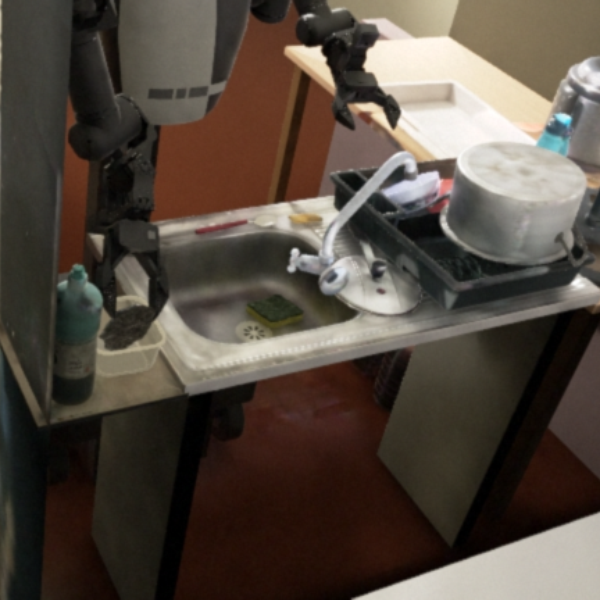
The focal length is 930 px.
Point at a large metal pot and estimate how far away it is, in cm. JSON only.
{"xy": [520, 200], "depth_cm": 184.1}
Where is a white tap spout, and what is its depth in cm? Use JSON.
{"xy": [340, 220], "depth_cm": 158.8}
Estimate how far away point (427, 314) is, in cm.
189.0
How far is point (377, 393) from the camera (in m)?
2.874
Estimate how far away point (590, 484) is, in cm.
272.8
